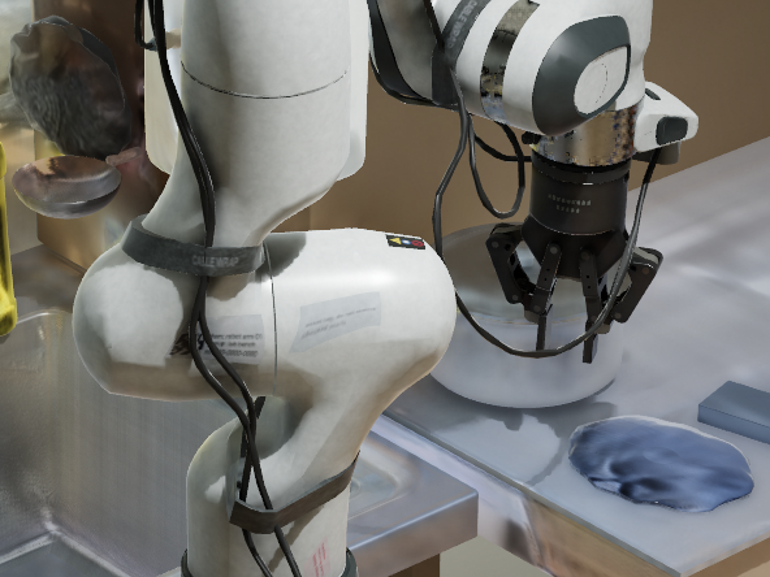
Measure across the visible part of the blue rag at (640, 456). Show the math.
Physical size ≈ 16.0 cm
Edge pixels: (568, 439), (754, 485)
Size in pixels = √((754 − 568)² + (485 − 439)²) = 192 px
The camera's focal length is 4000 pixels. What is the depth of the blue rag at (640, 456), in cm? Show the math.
Depth = focal length × physical size / size in pixels = 4000 × 16.0 / 192 = 333.3 cm
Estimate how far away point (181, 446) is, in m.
3.336
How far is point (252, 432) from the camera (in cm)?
264.9
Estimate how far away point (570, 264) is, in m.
3.094
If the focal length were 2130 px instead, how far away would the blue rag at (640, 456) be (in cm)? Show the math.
Depth = focal length × physical size / size in pixels = 2130 × 16.0 / 192 = 177.5 cm
